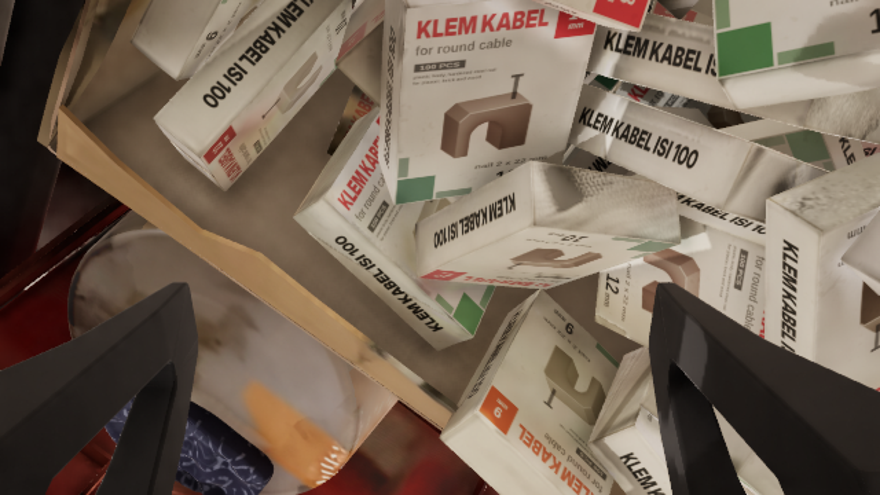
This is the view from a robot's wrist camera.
> Euclidean distance, fingertips → the point at 879,48 (inches)?
5.9 inches
> Are my finger tips less than 3.7 inches off from the small white box @ 503,246?
No
> How far ahead along the tool axis is the point at 201,311 from the TCP (inches)?
9.4 inches
> Sideways distance, fingertips to the point at 201,311 (inches)?
Left 4.4 inches
> What's the depth of the point at 858,46 in this frame (inches)?
9.9 inches
> Operator check: the point at 858,46 left or right of TCP?
Right
